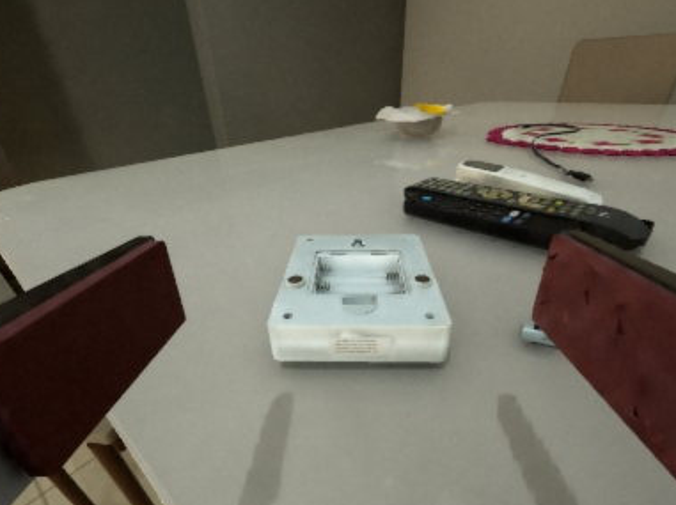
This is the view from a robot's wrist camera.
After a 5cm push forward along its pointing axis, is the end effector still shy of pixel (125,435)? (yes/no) No
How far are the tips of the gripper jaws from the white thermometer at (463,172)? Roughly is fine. 33cm
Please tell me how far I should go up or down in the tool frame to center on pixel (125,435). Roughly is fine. Down by 8cm
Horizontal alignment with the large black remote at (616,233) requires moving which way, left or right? Right
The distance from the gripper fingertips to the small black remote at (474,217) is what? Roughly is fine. 23cm
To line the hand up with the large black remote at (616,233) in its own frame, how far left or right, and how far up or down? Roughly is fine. Right by 19cm; down by 4cm
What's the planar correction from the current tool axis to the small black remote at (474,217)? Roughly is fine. Right by 10cm; down by 4cm
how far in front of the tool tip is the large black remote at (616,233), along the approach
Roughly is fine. 17cm
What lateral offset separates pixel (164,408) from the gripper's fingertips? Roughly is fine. Left by 8cm
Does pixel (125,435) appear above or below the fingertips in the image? Below
